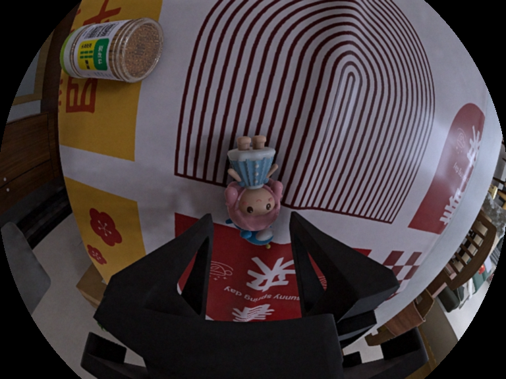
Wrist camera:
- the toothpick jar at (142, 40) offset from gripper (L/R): left by 6.0 centimeters
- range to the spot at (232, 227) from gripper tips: 3.5 centimeters
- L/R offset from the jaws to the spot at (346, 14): right by 6.3 centimeters
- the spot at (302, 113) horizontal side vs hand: right
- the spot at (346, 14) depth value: 6.2 centimeters
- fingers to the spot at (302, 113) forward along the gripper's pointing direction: 2.3 centimeters
